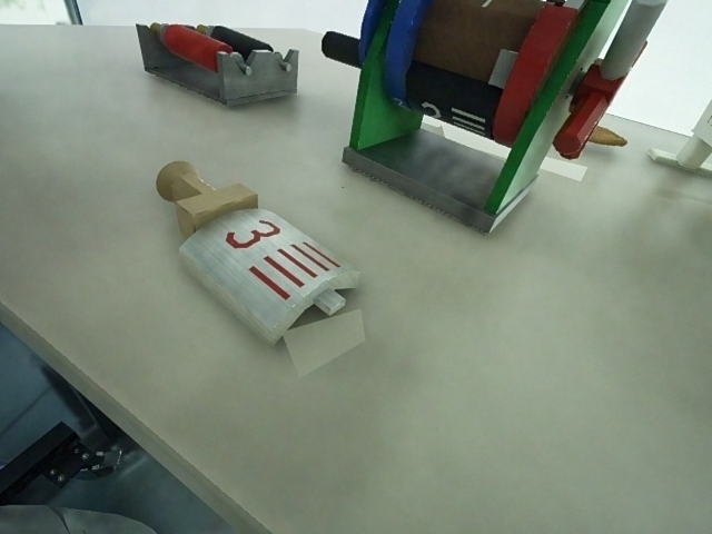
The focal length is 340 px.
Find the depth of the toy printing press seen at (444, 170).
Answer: about 0.249 m
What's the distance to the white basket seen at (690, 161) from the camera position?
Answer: about 0.401 m
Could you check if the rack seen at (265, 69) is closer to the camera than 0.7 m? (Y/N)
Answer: Y
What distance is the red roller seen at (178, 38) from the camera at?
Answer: about 0.321 m
